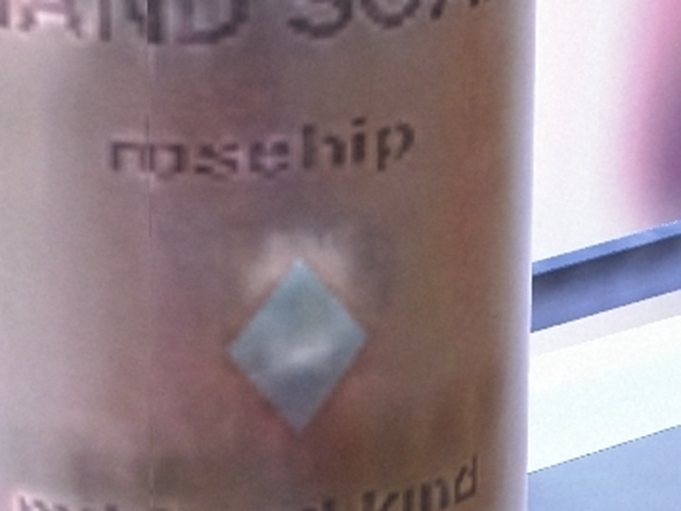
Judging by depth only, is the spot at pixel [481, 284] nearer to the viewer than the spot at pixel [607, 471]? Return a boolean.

True

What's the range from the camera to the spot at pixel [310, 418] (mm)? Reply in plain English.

The spot at pixel [310, 418] lies at roughly 403 millimetres from the camera.

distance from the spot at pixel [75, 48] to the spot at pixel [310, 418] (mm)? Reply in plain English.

The actual distance between the spot at pixel [75, 48] and the spot at pixel [310, 418] is close to 42 millimetres.

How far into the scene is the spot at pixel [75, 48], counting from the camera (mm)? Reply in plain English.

The distance from the camera to the spot at pixel [75, 48] is 391 millimetres.

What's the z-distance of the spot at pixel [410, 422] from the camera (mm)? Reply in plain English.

The spot at pixel [410, 422] lies at roughly 409 millimetres from the camera.

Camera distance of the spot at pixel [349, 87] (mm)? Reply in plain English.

The camera is separated from the spot at pixel [349, 87] by 394 millimetres.

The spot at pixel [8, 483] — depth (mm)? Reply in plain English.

The estimated depth of the spot at pixel [8, 483] from the camera is 409 millimetres.

